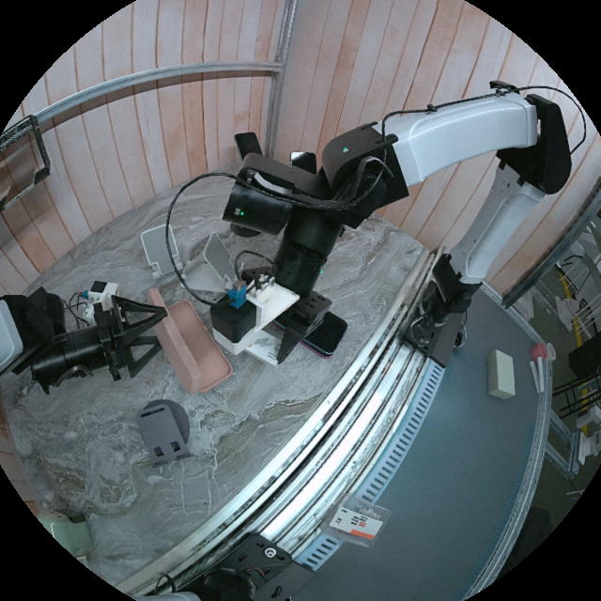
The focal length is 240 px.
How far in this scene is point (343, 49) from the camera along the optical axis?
0.406 m

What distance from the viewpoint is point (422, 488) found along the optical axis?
0.264 m

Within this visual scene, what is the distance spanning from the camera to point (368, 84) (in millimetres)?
462

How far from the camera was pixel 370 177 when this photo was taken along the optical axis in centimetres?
16.0

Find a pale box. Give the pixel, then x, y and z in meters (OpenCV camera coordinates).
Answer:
(498, 379), at (0.422, 0.169, 0.358)

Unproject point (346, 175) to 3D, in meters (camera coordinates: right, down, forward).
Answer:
(0.037, -0.103, 0.173)

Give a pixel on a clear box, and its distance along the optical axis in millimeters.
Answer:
[350, 528], 209 millimeters

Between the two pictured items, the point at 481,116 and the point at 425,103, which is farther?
the point at 425,103

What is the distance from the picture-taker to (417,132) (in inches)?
5.67

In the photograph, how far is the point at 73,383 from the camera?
263mm

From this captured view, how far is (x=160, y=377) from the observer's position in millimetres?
315

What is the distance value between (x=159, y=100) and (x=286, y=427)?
0.798m

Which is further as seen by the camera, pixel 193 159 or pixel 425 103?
pixel 193 159

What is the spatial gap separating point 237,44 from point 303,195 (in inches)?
28.49

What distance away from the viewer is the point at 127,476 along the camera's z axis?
0.697 feet

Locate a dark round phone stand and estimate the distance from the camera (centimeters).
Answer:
[165, 438], 24.6 centimeters

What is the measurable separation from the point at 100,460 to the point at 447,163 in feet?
1.941

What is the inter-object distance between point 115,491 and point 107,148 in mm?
724

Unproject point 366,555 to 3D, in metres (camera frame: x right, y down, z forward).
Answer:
(0.100, 0.385, 0.194)

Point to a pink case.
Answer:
[177, 331]

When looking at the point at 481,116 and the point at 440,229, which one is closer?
the point at 481,116
